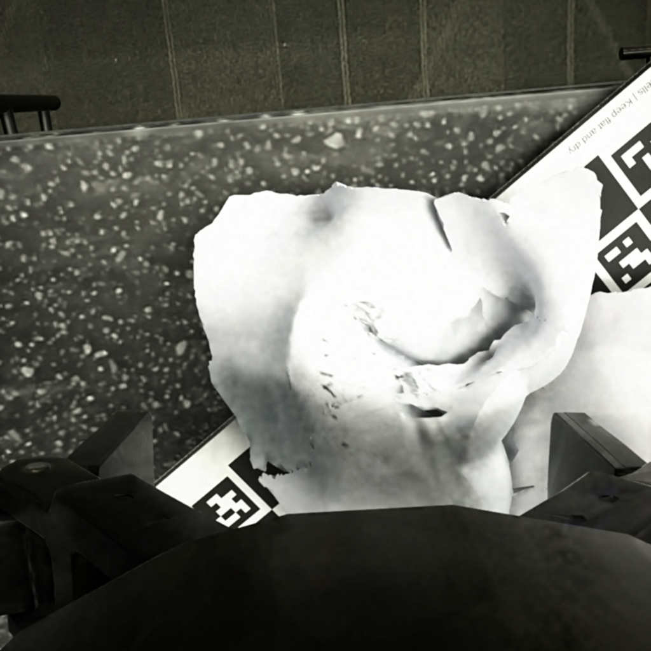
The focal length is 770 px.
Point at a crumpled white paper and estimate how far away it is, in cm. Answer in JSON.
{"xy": [377, 302], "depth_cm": 17.6}
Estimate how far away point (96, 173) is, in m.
0.220
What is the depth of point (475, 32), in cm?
102.8
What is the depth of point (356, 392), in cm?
17.0
